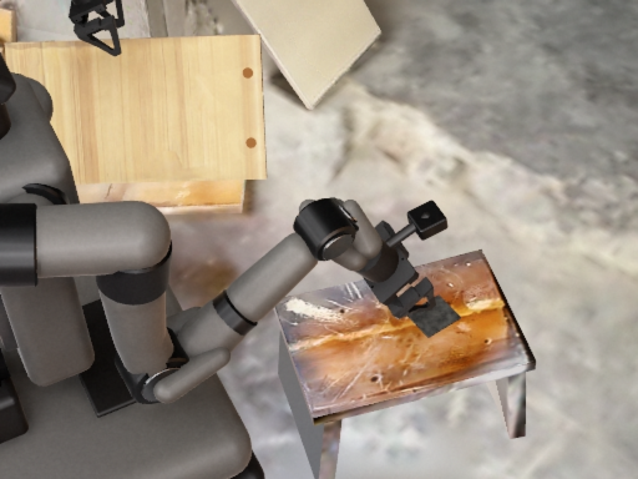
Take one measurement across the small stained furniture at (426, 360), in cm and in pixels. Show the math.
Real size: about 38.4 cm
Opposite edges: (286, 395), (524, 337)
Size in pixels = sqrt((524 - 286)^2 + (395 - 337)^2) = 245 px
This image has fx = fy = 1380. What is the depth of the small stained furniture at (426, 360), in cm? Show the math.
Distance = focal length * real size / size in pixels = 1380 * 38.4 / 245 = 216.3 cm
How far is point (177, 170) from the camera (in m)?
2.467
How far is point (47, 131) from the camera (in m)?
1.630
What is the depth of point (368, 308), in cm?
205.3
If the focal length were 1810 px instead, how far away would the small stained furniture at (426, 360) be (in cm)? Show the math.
Distance = focal length * real size / size in pixels = 1810 * 38.4 / 245 = 283.7 cm
